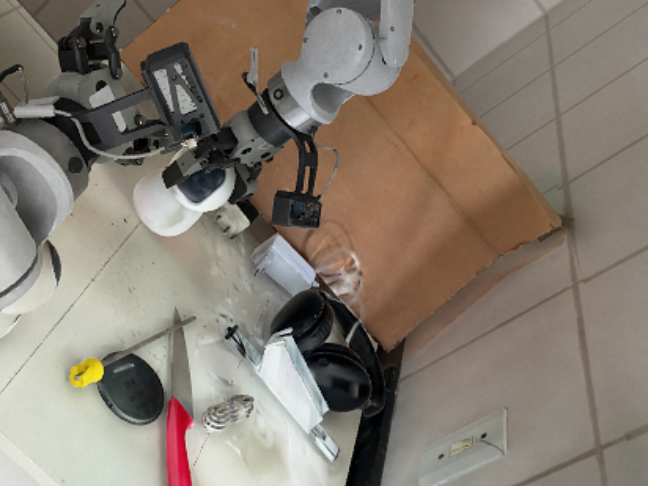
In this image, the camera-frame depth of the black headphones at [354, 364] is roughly 1138 mm.
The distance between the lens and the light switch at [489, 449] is 1018 mm.
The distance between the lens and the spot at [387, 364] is 1354 mm.
